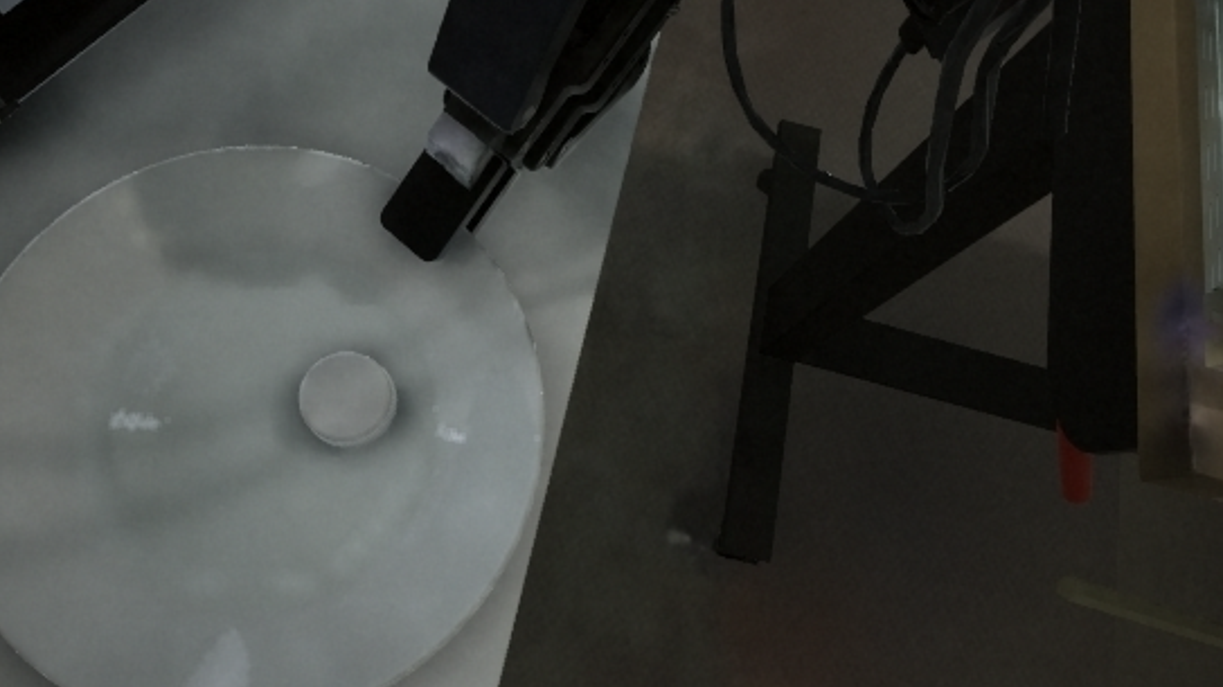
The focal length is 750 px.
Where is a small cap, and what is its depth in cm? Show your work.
Location: (347, 379)
Endpoints: (313, 365), (382, 434)
Size in the image = √((382 − 313)² + (434 − 365)²) = 98 px
True size ≈ 2.9 cm
Distance = focal length × true size ÷ size in the image = 750 × 2.9 ÷ 98 = 22.2 cm
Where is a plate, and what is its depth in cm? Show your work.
Location: (165, 404)
Endpoints: (9, 267), (472, 615)
Size in the image = √((472 − 9)² + (615 − 267)²) = 579 px
True size ≈ 17.0 cm
Distance = focal length × true size ÷ size in the image = 750 × 17.0 ÷ 579 = 22.0 cm
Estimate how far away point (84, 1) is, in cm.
23.9
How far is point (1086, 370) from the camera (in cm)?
40.0
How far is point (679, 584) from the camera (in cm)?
98.5
